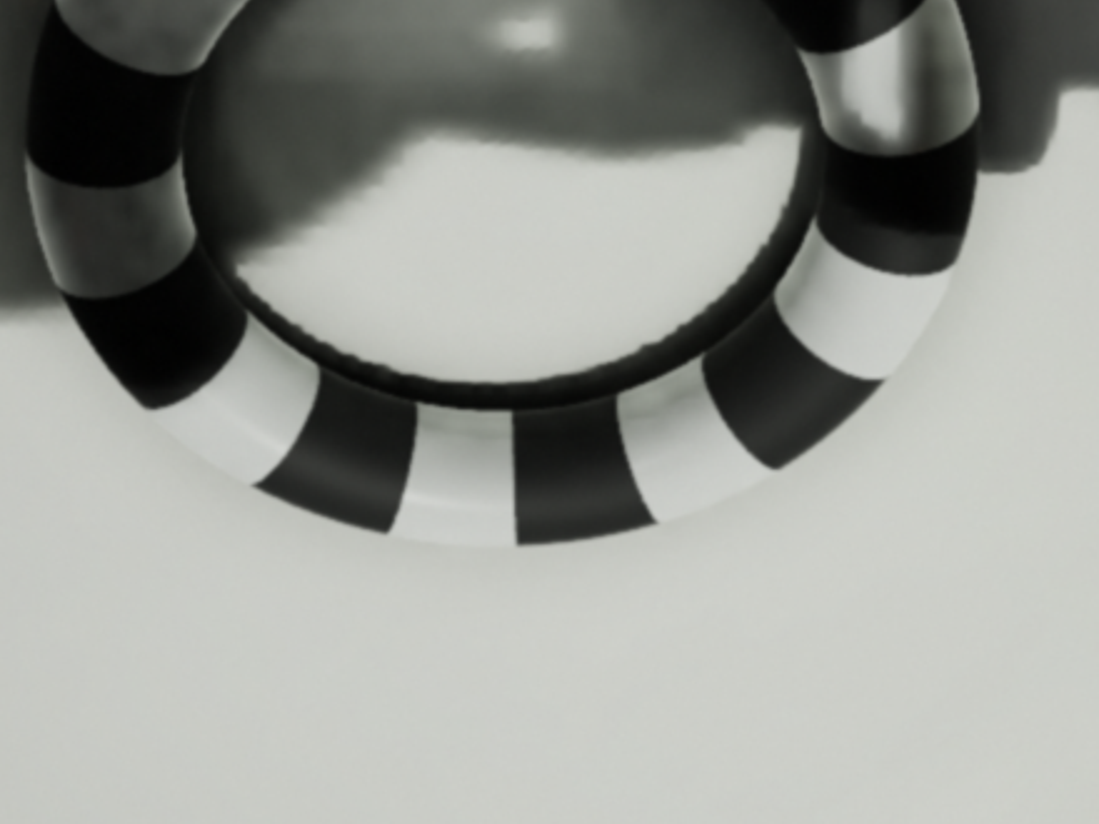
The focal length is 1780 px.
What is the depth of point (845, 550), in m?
0.142
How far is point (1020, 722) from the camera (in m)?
0.154
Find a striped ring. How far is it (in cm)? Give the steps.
Location: (111, 218)
Edge pixels: (24, 134), (978, 134)
Apparent span = 978 - 24 = 954 px
True span: about 5.8 cm
Depth = focal length * true span / apparent span = 1780 * 5.8 / 954 = 10.8 cm
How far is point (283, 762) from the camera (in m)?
0.157
